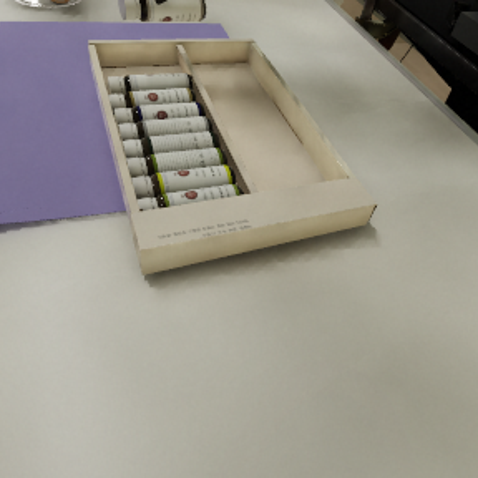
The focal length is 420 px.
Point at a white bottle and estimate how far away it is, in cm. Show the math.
Position in the image: (143, 100)
Edge pixels: (124, 100), (194, 94)
Span in pixels = sqrt((194 - 124)^2 + (100 - 94)^2) = 70 px
Actual span ≈ 6.3 cm
Distance = focal length * actual span / span in pixels = 420 * 6.3 / 70 = 37.8 cm
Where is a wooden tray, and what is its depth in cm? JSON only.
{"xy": [246, 88], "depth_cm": 46.7}
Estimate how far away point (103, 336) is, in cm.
25.5
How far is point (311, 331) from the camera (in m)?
0.28
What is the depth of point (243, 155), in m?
0.39
